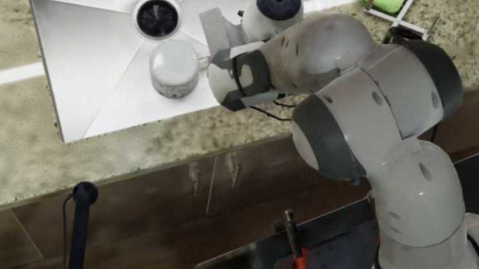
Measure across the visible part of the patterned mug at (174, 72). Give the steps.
Actual size ≈ 12.6 cm
Edge pixels: (165, 97), (186, 42)
Size in pixels = √((186 − 165)² + (97 − 42)²) = 59 px
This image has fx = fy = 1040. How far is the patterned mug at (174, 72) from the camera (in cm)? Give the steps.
Depth = focal length × actual size ÷ size in pixels = 1040 × 12.6 ÷ 59 = 222.1 cm
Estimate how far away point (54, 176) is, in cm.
194.9
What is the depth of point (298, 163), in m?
2.43
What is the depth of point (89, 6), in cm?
223.4
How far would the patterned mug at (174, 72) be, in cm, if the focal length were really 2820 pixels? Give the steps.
Depth = focal length × actual size ÷ size in pixels = 2820 × 12.6 ÷ 59 = 602.2 cm
